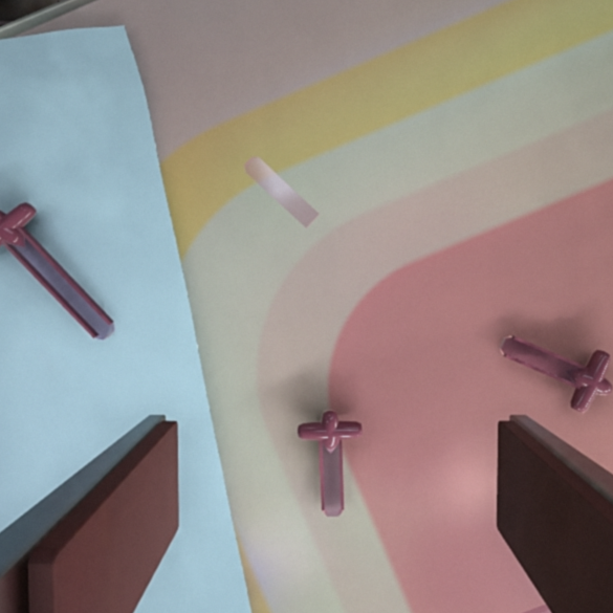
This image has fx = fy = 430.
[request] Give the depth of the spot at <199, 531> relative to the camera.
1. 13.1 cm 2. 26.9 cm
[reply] 1
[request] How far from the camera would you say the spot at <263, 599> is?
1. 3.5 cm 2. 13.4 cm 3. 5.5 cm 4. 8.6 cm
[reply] 2
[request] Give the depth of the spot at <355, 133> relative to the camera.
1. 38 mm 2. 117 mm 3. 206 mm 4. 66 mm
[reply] 2
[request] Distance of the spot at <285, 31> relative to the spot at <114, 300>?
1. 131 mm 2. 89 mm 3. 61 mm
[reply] 2
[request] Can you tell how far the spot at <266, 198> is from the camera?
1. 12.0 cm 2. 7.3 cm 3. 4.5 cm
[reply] 1
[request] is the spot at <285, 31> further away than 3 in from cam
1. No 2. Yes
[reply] 2
